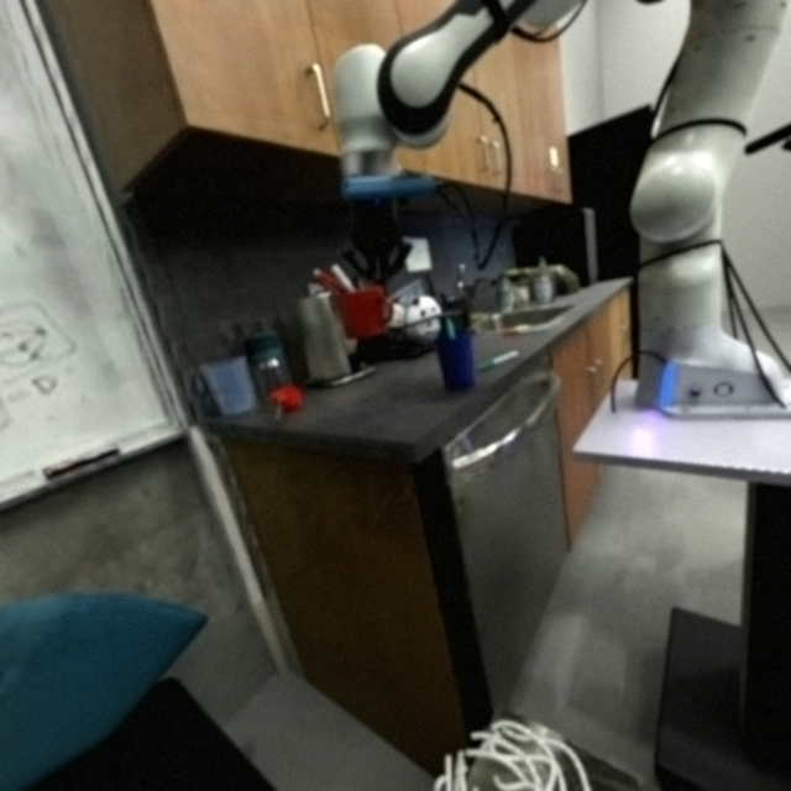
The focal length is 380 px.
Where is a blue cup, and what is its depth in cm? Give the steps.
Location: (461, 372)
Opposite edges: (452, 337), (463, 389)
Size in the image = √((463 − 452)² + (389 − 337)²) = 53 px
Actual size ≈ 10.1 cm
Distance from the camera = focal length × actual size ÷ size in the image = 380 × 10.1 ÷ 53 = 72.4 cm
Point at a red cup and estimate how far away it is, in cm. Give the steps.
Location: (362, 313)
Opposite edges: (338, 319), (394, 305)
Size in the image = √((394 − 338)² + (319 − 305)²) = 58 px
Actual size ≈ 10.1 cm
Distance from the camera = focal length × actual size ÷ size in the image = 380 × 10.1 ÷ 58 = 66.2 cm
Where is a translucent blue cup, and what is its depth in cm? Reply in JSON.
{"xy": [232, 402], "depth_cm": 85.8}
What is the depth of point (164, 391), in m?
0.937
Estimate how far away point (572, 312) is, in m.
1.407
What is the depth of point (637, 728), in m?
0.871
